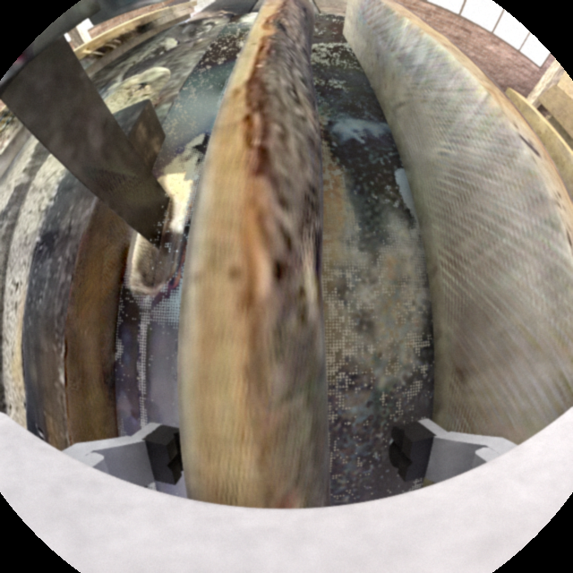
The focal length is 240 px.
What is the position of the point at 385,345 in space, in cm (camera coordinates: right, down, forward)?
(6.8, 4.0, 15.4)

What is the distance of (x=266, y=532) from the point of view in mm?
23

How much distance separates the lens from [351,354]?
0.501 feet

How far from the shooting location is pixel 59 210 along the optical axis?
5.09 inches

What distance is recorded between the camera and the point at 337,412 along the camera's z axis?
0.470 feet

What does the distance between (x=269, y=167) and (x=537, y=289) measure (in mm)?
118

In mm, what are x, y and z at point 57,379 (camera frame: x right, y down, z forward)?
(-149, 60, 100)

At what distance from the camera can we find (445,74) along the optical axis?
0.310 ft

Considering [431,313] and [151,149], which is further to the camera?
[151,149]

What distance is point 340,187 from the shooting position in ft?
0.60

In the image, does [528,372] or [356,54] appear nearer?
[528,372]

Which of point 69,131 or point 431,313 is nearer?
point 69,131

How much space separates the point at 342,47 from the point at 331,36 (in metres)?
0.07

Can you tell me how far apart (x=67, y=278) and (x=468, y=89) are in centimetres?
27.7

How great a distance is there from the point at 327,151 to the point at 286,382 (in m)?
0.20

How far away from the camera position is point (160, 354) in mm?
152

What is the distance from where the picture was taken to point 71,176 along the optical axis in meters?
0.14

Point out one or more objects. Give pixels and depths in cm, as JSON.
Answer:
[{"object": "pale wooden plank", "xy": [244, 255], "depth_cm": 5.6}]
